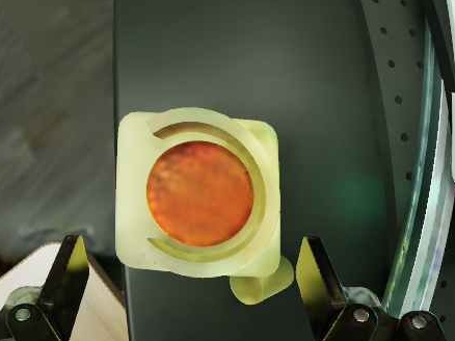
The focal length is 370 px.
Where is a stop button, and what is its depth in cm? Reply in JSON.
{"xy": [208, 197], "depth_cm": 13.2}
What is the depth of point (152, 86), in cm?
23.3
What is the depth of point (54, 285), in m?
0.108
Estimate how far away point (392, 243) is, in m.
0.210
